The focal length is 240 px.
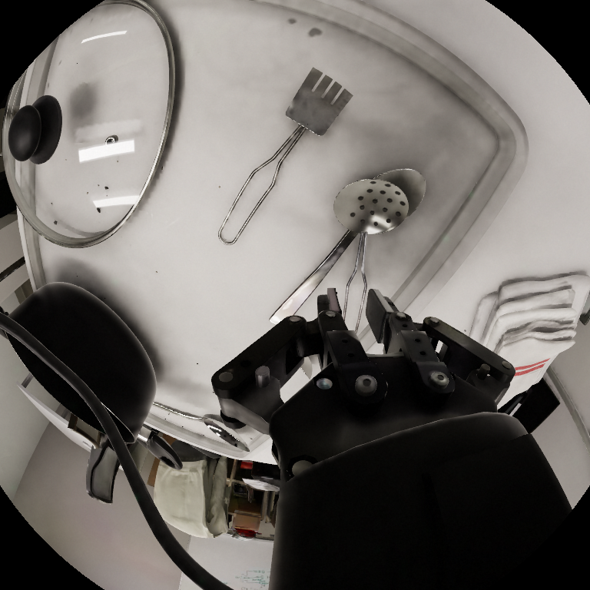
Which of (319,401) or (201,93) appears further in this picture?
(201,93)

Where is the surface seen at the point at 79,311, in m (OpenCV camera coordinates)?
(-0.226, 0.017, 0.182)

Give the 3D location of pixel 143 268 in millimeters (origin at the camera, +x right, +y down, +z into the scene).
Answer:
(-146, -26, 201)

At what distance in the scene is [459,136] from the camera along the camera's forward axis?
0.372 feet

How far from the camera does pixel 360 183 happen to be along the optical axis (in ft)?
0.42

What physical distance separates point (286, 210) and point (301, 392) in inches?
4.99

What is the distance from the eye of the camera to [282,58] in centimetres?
10.0

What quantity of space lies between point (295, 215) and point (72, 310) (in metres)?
0.24

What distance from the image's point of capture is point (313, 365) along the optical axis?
0.831 feet

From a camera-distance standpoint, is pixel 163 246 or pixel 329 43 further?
pixel 163 246

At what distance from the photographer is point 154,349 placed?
0.881ft

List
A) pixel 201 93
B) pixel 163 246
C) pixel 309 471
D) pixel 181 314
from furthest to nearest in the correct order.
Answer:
pixel 181 314, pixel 163 246, pixel 201 93, pixel 309 471

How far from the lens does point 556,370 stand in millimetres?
432

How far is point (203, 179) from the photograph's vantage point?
6.00 inches

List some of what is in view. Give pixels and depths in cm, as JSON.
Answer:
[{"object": "silver spoon", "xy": [287, 307], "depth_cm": 20.8}, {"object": "small silver spatula", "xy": [313, 107], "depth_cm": 11.7}, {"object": "small silver skimmer", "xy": [380, 215], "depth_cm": 15.3}]

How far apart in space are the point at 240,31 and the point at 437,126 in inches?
5.71

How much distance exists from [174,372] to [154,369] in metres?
0.04

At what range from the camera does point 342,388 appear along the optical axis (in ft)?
0.24
